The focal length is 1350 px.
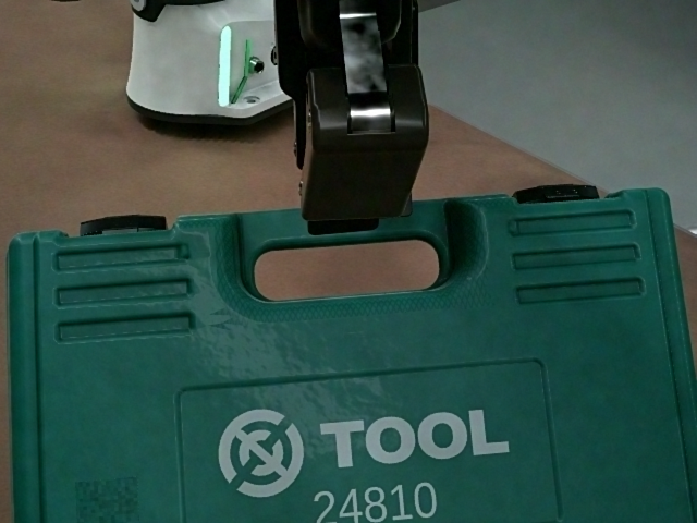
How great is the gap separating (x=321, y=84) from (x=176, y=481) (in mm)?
350

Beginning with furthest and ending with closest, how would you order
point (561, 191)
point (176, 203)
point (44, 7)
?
point (44, 7), point (176, 203), point (561, 191)

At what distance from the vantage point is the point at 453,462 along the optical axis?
63.9 cm

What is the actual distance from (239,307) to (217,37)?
659mm

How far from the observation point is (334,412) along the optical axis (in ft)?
2.103

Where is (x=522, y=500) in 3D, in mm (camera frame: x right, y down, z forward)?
(82, 113, 637)

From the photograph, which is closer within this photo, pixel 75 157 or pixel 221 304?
pixel 221 304

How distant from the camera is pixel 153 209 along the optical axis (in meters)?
1.187

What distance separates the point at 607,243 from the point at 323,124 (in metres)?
0.386

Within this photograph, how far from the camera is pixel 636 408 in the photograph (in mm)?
651

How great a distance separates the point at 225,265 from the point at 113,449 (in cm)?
10.3

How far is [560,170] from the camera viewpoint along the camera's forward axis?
1239mm

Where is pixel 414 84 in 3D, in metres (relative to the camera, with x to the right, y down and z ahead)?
(0.015, -0.041, 0.316)

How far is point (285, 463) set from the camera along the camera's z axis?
2.077 feet

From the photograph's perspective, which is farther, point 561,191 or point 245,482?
point 561,191

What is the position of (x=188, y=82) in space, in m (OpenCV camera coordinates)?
(-0.152, -0.170, 1.284)

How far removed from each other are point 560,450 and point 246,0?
2.457 feet

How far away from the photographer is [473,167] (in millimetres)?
1247

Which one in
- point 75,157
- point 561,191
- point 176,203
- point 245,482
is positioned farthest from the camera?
point 75,157

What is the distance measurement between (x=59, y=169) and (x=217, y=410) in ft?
2.208

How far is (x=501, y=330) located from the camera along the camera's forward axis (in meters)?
0.655

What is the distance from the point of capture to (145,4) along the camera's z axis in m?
1.264

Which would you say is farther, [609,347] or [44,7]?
[44,7]
